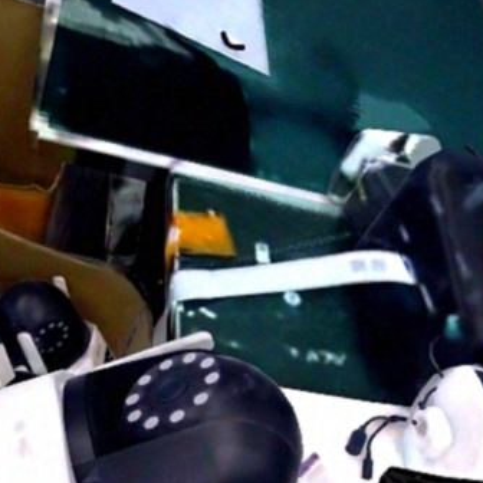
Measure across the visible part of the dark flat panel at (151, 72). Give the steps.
True span ≈ 28.3 cm
Edge pixels: (51, 49), (242, 93)
Span in the image = √((242 - 51)² + (93 - 49)²) = 196 px
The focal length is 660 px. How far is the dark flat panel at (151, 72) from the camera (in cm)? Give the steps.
Distance from the camera = focal length · true span / span in the image = 660 · 28.3 / 196 = 95.3 cm
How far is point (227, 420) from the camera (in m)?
0.311
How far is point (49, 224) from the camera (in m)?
0.995
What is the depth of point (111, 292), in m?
0.929
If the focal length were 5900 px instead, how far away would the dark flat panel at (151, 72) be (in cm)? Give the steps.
Distance from the camera = focal length · true span / span in the image = 5900 · 28.3 / 196 = 851.9 cm
